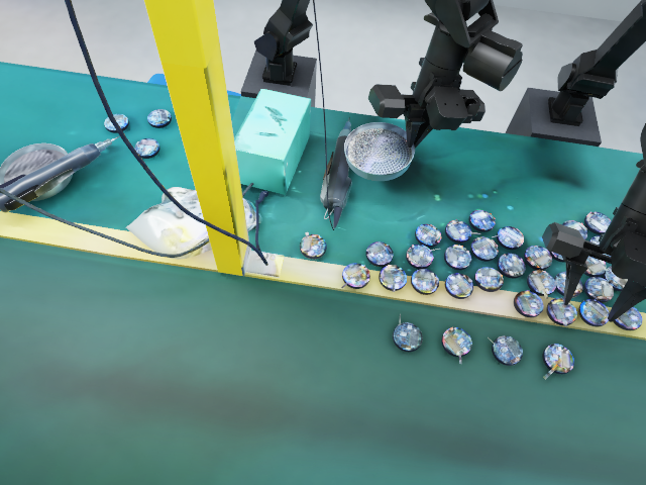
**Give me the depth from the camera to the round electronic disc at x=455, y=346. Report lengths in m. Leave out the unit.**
0.738

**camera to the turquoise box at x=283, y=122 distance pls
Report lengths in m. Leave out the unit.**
0.842

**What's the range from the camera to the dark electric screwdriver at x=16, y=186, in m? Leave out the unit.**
0.800

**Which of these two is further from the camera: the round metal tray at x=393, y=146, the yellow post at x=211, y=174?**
round metal tray

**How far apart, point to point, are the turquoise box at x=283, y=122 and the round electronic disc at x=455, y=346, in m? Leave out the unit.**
0.464

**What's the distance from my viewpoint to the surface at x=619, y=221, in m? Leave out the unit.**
0.627

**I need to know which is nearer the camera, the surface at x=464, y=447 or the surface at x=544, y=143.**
surface at x=464, y=447

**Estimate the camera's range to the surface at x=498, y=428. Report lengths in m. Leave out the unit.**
0.688

